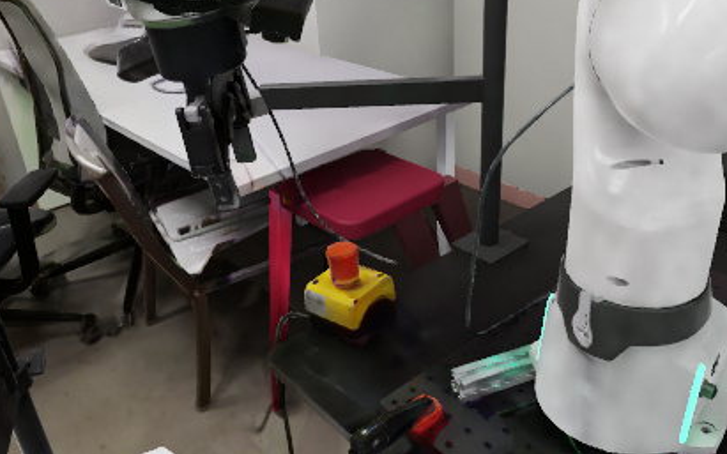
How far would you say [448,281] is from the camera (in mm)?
864

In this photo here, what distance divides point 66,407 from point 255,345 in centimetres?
55.9

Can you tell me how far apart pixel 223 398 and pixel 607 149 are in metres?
1.610

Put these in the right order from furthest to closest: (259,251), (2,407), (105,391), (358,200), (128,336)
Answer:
(259,251)
(128,336)
(105,391)
(358,200)
(2,407)

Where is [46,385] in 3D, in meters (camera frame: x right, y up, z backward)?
(-0.941, -0.474, -1.999)

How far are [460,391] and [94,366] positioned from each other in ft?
5.588

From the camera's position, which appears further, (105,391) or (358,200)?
(105,391)

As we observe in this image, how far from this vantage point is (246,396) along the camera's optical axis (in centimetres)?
190.2

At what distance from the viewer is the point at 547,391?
0.602m

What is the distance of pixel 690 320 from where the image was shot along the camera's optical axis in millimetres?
511

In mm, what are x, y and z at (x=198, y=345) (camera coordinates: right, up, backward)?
(-436, -315, -1776)

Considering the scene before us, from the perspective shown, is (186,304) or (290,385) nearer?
(290,385)

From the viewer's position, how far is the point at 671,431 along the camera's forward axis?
1.795 feet

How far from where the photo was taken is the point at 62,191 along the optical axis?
7.630 feet

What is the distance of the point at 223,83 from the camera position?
1.893 ft

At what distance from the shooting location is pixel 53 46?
5.773 feet

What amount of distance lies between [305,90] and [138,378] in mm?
1449

